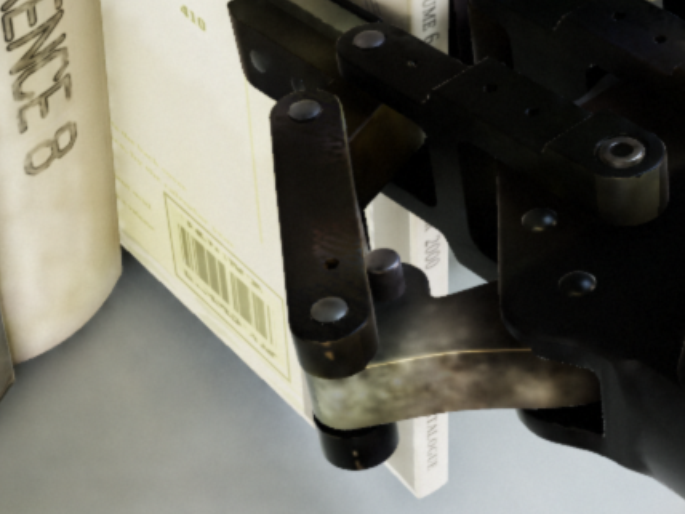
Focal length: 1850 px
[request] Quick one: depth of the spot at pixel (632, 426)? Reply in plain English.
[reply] Seen from the camera, the spot at pixel (632, 426) lies at a depth of 24.5 cm.
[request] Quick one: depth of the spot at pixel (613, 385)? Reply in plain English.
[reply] Seen from the camera, the spot at pixel (613, 385) lies at a depth of 24.4 cm.
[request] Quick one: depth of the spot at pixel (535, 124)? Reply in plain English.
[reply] Seen from the camera, the spot at pixel (535, 124) lies at a depth of 26.9 cm.
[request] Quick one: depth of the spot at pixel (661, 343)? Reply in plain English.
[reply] Seen from the camera, the spot at pixel (661, 343) lies at a depth of 24.1 cm.
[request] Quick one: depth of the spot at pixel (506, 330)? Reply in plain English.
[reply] Seen from the camera, the spot at pixel (506, 330) lies at a depth of 25.2 cm.
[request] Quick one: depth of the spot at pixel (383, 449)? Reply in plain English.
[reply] Seen from the camera, the spot at pixel (383, 449) lies at a depth of 26.2 cm.
